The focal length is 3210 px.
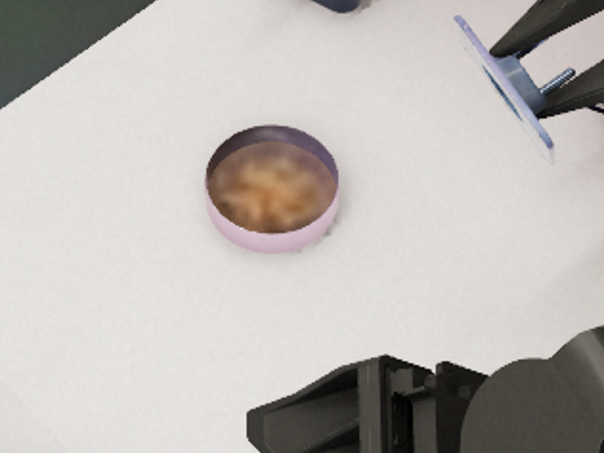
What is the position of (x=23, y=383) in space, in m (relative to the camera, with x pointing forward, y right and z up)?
(1.403, -0.122, -0.069)

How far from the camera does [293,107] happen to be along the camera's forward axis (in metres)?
1.488

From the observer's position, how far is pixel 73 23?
1514 mm

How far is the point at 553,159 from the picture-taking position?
1.292m

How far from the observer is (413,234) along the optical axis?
1.450 m

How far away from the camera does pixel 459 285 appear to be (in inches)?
56.50

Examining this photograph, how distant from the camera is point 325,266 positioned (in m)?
1.440

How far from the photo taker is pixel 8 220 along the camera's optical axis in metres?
1.451

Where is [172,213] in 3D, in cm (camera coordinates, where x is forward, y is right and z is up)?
(145.4, -5.8, 0.6)

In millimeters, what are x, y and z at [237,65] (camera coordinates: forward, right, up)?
(1500, -30, 75)

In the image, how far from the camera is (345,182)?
1.465 m

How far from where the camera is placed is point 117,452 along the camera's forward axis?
1.385m
